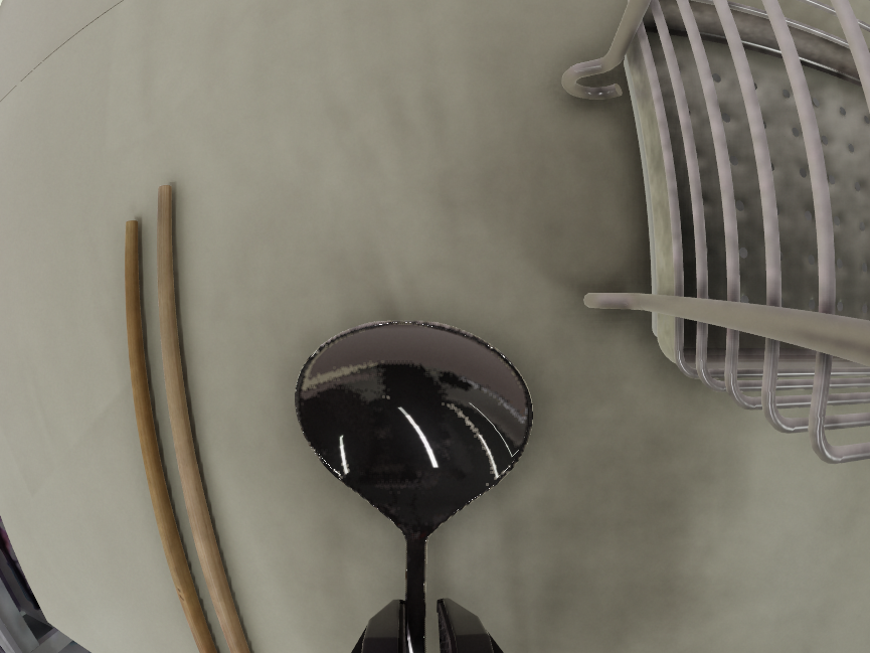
### Give the distance from the end effector fingertips to the wooden chopstick at (219, 604).
A) 93mm
B) 147mm
C) 232mm
A) 93mm

